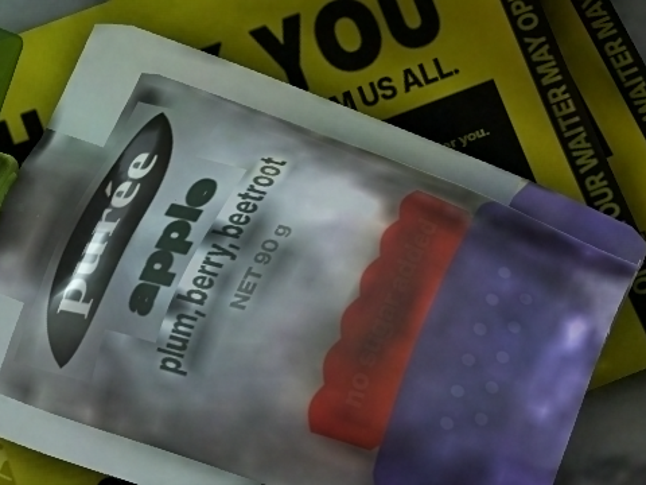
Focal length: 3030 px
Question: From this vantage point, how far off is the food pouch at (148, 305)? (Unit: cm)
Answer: Measured from the camera, the food pouch at (148, 305) is 53.0 cm away.

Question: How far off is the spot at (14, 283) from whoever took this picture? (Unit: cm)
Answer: The depth of the spot at (14, 283) is 54.0 cm.

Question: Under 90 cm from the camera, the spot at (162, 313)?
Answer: yes

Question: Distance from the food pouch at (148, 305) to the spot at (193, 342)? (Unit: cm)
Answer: The straight-line distance between the spot at (193, 342) and the food pouch at (148, 305) is 1.1 cm.

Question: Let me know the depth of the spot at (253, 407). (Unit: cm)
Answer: The spot at (253, 407) is at a depth of 52.1 cm.

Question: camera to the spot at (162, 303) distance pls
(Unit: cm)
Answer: The distance between the lens and the spot at (162, 303) is 52.9 cm.

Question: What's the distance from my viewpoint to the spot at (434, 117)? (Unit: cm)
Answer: The range from the camera to the spot at (434, 117) is 56.3 cm.

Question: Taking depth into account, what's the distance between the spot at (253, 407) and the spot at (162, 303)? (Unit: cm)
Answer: The distance from the spot at (253, 407) to the spot at (162, 303) is 2.5 cm.

